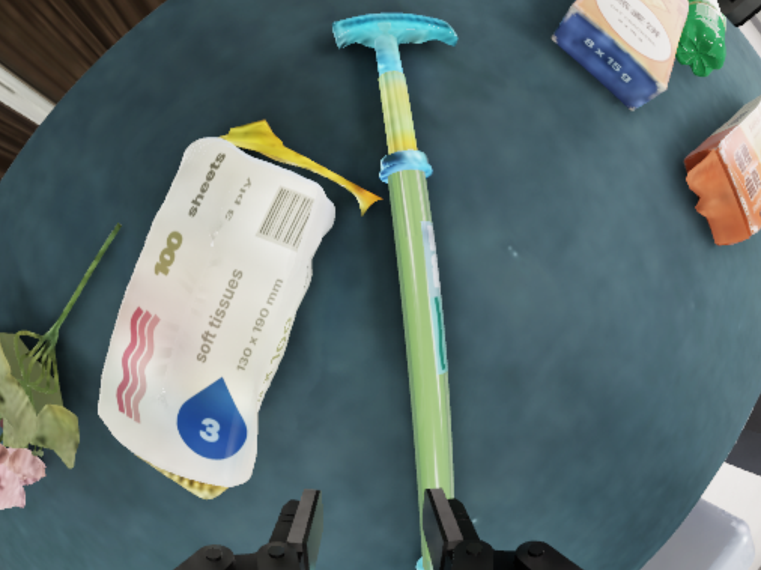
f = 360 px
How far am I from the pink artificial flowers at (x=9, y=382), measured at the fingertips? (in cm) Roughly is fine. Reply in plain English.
Looks like 24 centimetres.
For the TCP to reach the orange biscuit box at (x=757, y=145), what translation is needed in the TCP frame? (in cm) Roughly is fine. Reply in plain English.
Move 38 centimetres right, 22 centimetres up and 6 centimetres forward.
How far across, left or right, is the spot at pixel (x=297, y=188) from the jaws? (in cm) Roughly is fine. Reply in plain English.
Should be 4 centimetres left.
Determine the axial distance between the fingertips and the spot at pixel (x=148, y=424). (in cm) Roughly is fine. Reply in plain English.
Around 3 centimetres to go.
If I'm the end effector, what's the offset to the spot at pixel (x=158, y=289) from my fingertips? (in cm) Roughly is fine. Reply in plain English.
Head 11 centimetres left, 9 centimetres up and 4 centimetres forward.
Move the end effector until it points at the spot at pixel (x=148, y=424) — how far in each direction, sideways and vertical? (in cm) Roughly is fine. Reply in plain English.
It needs 12 centimetres left and 2 centimetres up.
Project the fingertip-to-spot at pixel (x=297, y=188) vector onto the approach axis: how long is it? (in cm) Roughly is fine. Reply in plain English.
About 4 centimetres along the axis.
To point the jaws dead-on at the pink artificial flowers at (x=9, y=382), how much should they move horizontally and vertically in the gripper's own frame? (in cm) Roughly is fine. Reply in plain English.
In the tool frame, pointing the fingers straight at the pink artificial flowers at (x=9, y=382) calls for a shift of 24 centimetres left and 2 centimetres up.
